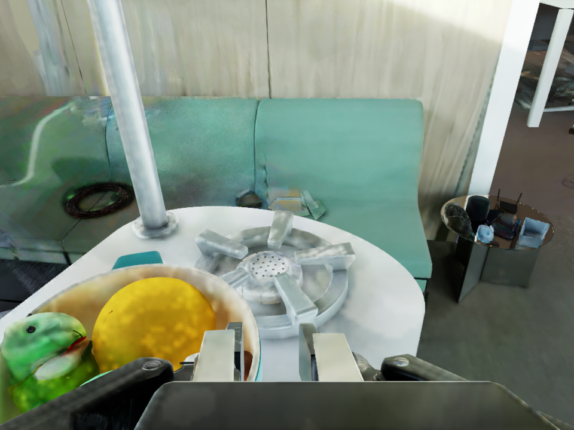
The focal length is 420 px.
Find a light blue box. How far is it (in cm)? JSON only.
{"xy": [528, 234], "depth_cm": 180.7}
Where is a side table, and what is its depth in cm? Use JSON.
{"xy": [473, 255], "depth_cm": 184.6}
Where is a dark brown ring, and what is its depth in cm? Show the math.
Position in the image: (81, 214)
Edges: (67, 210), (126, 193)
Span in pixels = √((126 - 67)² + (210 - 193)²) = 61 px
Physical span ≈ 28.5 cm
Distance = focal length × physical span / span in pixels = 420 × 28.5 / 61 = 196.2 cm
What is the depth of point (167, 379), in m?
0.125
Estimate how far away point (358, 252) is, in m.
0.383
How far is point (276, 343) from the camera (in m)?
0.300
